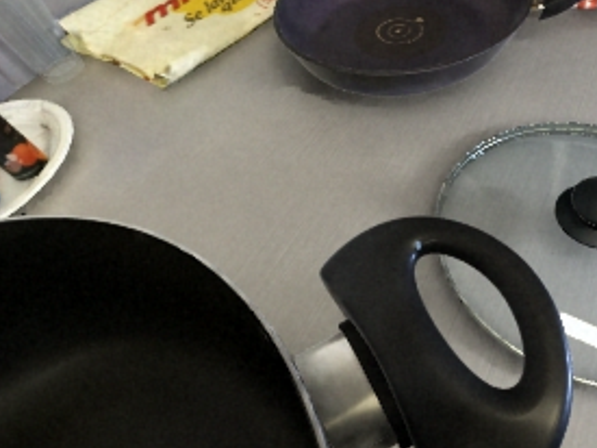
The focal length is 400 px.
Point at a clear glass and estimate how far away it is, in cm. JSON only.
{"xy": [16, 20], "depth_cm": 48.8}
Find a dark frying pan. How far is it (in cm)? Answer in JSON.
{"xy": [426, 22], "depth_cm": 52.8}
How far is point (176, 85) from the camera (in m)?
0.530
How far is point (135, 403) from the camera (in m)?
0.205
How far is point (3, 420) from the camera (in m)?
0.203
